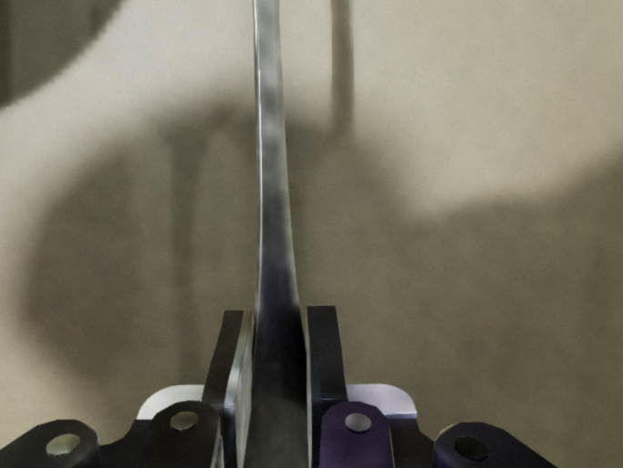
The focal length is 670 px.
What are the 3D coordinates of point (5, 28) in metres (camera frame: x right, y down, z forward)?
(-0.082, -0.055, 0.179)

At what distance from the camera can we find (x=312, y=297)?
0.663 ft

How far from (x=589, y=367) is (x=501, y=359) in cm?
2.8

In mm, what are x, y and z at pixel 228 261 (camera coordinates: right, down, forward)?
(-25, 8, 199)

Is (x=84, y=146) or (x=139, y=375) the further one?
(x=139, y=375)

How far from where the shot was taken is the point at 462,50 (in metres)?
0.179

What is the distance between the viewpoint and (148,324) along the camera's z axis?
0.675 ft

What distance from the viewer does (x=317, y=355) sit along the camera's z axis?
5.27 inches

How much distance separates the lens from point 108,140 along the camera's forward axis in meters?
0.188

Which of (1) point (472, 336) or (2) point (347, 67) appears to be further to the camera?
(1) point (472, 336)

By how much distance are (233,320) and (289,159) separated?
57 mm

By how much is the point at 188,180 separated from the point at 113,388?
2.90 inches

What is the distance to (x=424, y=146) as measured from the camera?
187 mm

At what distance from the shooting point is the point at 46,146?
18.9 centimetres

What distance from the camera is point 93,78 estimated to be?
0.599 feet

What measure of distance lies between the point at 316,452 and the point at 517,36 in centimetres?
11.9

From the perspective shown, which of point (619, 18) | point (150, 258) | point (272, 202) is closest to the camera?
point (272, 202)

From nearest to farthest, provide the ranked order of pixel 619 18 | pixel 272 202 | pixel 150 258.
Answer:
pixel 272 202
pixel 619 18
pixel 150 258

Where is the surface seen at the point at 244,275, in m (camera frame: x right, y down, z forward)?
(-0.020, 0.013, 0.200)

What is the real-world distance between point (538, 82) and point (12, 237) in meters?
0.156

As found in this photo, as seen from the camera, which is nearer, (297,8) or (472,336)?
(297,8)

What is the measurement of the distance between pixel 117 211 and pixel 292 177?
0.052m

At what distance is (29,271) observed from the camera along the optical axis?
20.1 cm
